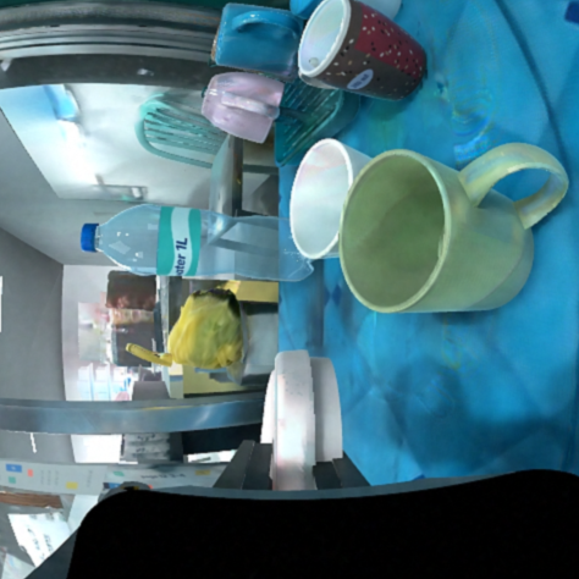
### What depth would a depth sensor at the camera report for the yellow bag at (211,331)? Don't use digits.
five hundred eighty-three millimetres

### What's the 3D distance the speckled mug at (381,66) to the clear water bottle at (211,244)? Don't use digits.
two hundred thirty-two millimetres

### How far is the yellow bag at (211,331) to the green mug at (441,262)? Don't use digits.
five hundred seventeen millimetres

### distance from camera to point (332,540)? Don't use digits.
twenty-four millimetres

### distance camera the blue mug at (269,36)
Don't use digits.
two hundred sixty-two millimetres

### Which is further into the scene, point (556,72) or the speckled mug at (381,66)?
the speckled mug at (381,66)

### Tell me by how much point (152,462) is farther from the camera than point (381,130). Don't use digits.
two hundred ninety millimetres

